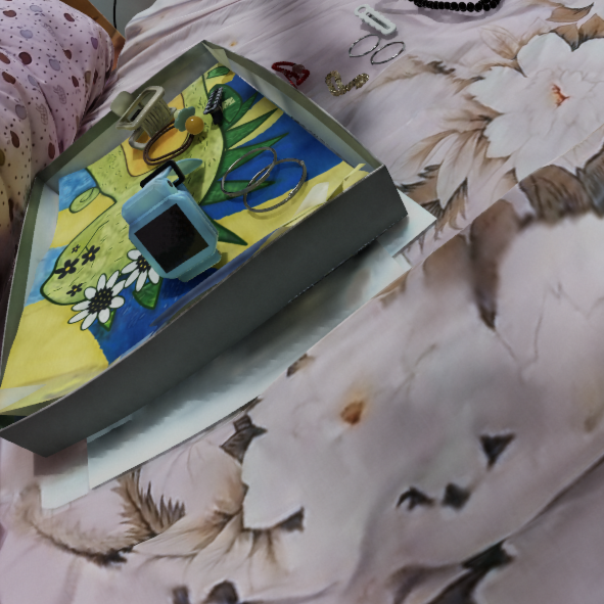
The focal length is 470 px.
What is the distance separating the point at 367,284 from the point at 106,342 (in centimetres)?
15.9

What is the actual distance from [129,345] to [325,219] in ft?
0.447

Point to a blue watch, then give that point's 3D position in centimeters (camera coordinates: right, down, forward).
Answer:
(176, 236), at (-7.0, -3.7, 25.6)

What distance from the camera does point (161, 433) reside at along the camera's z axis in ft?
0.765

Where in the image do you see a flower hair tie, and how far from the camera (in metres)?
(192, 127), 0.371 metres

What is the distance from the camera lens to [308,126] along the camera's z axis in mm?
313

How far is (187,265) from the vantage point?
0.266m

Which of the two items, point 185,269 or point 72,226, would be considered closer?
point 185,269

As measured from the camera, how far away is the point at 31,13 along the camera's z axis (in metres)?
0.485

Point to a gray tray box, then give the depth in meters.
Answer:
(140,378), 0.227 meters

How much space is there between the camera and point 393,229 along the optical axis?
0.777ft

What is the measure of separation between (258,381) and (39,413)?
11.7cm

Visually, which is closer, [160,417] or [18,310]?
[160,417]

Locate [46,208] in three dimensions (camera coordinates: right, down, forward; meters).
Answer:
(-0.271, -0.098, 0.446)

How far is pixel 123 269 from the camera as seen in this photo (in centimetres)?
32.4

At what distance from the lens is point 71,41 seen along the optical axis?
53.9 cm

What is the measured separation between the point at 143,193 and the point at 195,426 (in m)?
0.128

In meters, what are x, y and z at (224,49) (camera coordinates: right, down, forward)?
(-0.068, -0.244, 0.409)

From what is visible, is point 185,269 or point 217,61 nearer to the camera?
point 185,269

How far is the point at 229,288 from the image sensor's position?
0.720 feet
